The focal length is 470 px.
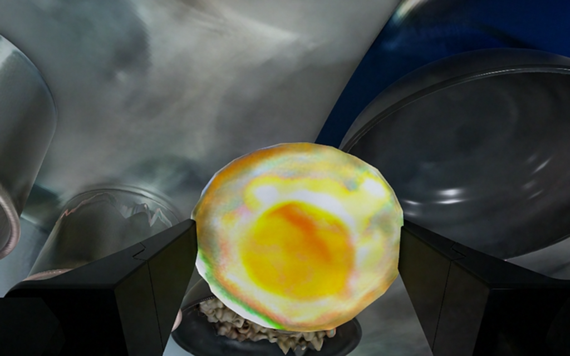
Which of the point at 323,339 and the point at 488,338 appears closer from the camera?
the point at 488,338

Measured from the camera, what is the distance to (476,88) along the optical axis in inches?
12.59

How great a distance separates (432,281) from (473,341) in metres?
0.026

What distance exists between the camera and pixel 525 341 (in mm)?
113

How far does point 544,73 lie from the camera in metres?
0.295

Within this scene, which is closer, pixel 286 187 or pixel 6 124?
pixel 286 187

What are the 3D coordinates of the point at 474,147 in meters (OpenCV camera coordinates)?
(0.145, -0.023, 0.363)

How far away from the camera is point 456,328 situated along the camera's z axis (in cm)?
13.6

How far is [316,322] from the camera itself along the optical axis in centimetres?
19.3

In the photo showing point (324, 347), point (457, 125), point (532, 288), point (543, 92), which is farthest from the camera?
point (324, 347)

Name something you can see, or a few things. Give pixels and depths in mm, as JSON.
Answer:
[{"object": "fried egg", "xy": [292, 247], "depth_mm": 180}]

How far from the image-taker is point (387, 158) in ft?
1.201

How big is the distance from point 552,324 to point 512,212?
11.64 inches

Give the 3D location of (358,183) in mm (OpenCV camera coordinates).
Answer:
(26, 2, 169)

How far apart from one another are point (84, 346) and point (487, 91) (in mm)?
294

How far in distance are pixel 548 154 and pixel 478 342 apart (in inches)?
10.72

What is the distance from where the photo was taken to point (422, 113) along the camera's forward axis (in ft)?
1.108

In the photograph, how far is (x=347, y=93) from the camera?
33.4cm
